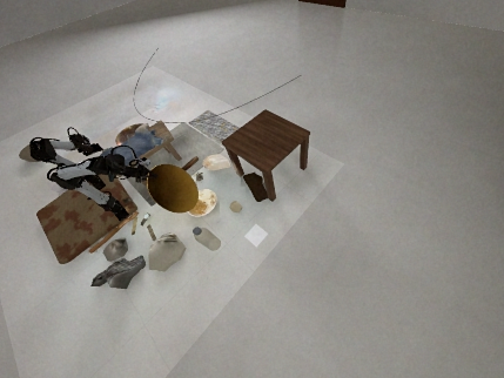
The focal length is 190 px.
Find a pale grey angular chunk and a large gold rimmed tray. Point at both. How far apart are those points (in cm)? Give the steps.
Pale grey angular chunk: at (158, 258), depth ≈ 117.1 cm
Large gold rimmed tray: at (169, 195), depth ≈ 112.8 cm
Difference across the image ≈ 40.9 cm
Depth difference = 117.1 − 112.8 = 4.3 cm
Total distance = √(difference across the image² + depth difference²) = √(40.9² + 4.3²) = 41.1 cm
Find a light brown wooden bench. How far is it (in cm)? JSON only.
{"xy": [160, 126], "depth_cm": 151.8}
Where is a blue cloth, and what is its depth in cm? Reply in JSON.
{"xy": [145, 137], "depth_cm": 144.9}
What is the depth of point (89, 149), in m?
1.54
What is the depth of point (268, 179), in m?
1.15
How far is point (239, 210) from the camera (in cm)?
135.2
